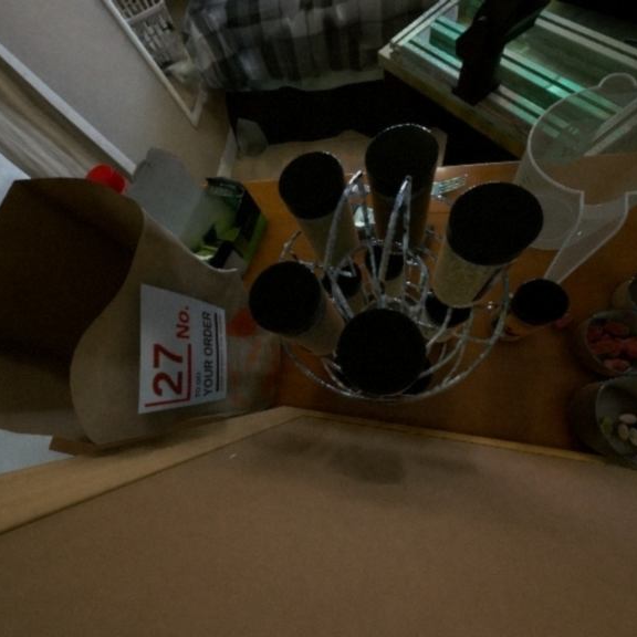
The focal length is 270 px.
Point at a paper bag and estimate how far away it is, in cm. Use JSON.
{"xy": [98, 361], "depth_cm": 13.8}
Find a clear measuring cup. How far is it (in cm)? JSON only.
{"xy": [584, 135], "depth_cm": 31.3}
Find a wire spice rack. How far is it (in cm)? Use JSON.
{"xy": [387, 243], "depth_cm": 12.3}
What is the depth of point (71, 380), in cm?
12.6
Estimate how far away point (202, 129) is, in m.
1.54
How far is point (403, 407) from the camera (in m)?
0.34
